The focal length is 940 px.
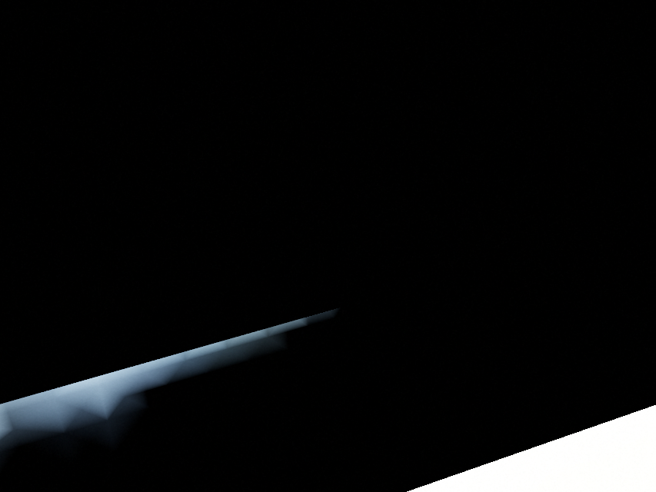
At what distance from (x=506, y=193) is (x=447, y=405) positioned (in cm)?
59.6

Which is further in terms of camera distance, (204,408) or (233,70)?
(204,408)

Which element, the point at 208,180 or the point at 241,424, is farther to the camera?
the point at 241,424

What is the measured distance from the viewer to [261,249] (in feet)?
5.02

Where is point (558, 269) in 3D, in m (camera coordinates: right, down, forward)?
(0.471, 0.048, 1.928)

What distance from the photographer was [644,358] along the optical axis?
230.2 centimetres

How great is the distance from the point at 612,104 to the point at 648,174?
0.766 feet

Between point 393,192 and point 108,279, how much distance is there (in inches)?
18.99

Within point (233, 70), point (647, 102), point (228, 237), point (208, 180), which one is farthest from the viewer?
point (647, 102)

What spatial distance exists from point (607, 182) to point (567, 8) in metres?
0.44

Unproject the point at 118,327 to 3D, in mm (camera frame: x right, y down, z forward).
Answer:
(-340, 132, 1520)

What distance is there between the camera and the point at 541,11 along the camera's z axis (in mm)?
1471

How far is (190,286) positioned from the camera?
4.997 ft

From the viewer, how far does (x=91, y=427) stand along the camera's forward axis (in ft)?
5.56

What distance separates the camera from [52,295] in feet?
4.67

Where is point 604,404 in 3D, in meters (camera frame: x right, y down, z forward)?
(0.694, 0.399, 2.375)

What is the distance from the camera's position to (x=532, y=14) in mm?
1431

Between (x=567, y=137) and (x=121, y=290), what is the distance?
824 millimetres

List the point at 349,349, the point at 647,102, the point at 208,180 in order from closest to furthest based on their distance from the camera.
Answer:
1. the point at 208,180
2. the point at 647,102
3. the point at 349,349

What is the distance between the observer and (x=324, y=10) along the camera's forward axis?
4.215 ft

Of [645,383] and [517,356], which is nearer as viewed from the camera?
[517,356]

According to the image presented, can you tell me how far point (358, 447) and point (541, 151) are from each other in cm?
79.3

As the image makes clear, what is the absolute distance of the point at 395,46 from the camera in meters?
1.37
